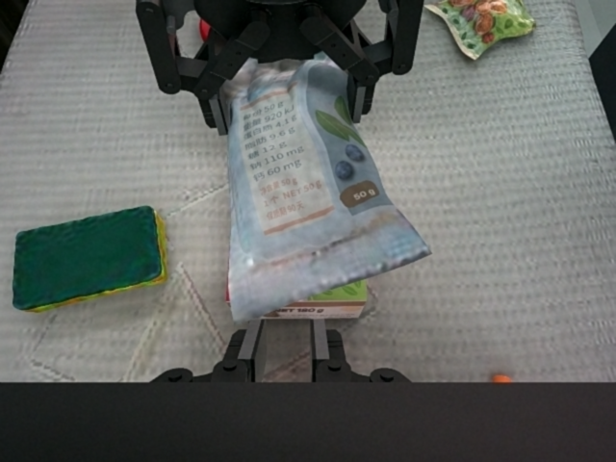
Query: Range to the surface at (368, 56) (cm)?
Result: 25.9cm
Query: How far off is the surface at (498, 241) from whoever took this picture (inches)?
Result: 14.8in
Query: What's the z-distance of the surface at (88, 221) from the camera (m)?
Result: 0.343m
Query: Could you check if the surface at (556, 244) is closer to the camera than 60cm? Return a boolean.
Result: true
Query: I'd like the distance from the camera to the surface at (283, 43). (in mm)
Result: 231mm
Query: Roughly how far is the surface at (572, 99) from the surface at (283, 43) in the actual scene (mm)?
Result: 348mm
